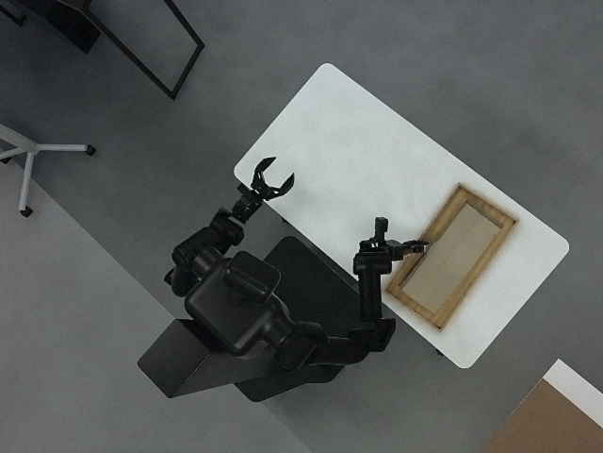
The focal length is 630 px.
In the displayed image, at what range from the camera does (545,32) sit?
10.628 ft

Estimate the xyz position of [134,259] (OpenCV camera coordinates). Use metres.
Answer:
(-0.912, 0.177, 3.444)

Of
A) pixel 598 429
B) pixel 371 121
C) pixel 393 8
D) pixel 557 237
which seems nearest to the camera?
pixel 557 237

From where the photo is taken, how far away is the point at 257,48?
3531 mm

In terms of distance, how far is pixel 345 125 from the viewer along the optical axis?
2512mm

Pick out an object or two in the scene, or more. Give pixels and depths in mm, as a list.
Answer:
- tan towel [443, 252]: 2323 mm
- wooden tray [481, 260]: 2318 mm

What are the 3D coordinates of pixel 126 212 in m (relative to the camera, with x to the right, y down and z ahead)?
(-0.969, -0.076, 3.502)

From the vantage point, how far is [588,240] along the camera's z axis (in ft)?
9.908

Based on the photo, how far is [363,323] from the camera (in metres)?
2.821

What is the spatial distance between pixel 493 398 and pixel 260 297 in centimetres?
168.5

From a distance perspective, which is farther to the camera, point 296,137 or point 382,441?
point 382,441

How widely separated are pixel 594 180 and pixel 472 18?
41.30 inches

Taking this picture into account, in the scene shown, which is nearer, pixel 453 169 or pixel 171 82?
pixel 453 169

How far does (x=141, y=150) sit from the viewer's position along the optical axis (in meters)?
3.553

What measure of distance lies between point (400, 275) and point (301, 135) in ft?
2.251

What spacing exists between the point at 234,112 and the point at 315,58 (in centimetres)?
53.6

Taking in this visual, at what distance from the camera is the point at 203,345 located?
5.849 feet

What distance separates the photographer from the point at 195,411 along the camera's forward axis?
3.229 m
